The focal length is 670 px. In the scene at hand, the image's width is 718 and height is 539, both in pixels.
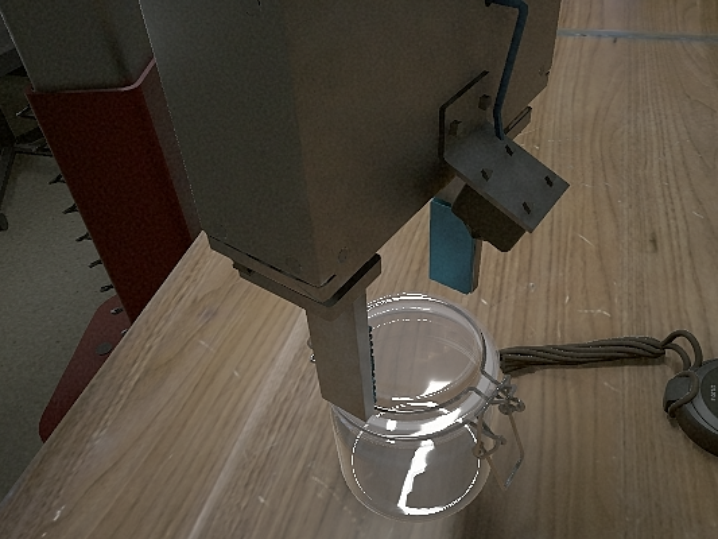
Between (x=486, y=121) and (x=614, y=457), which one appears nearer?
(x=486, y=121)

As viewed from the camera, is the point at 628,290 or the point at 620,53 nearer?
the point at 628,290

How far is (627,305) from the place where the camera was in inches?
16.57

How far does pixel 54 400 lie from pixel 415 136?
111.3cm

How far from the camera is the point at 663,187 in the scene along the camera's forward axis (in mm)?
509

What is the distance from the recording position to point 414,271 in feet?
1.52

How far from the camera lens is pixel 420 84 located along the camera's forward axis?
178mm

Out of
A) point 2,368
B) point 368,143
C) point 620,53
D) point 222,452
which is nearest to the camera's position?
point 368,143

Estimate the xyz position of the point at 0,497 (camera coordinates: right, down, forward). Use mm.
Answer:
(-722, 461, 1381)

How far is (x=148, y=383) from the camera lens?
0.41 m

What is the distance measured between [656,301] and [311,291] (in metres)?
0.32

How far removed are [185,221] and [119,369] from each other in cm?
50.2

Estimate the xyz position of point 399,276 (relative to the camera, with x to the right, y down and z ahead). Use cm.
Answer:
(2.8, 0.5, 46.2)

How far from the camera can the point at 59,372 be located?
1625 mm

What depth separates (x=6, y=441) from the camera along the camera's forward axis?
4.879 feet

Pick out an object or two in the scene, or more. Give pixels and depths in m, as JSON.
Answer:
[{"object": "clear hinged jar", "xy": [389, 468], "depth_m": 0.294}]

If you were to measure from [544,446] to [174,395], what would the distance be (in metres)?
0.21

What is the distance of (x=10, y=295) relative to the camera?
1859mm
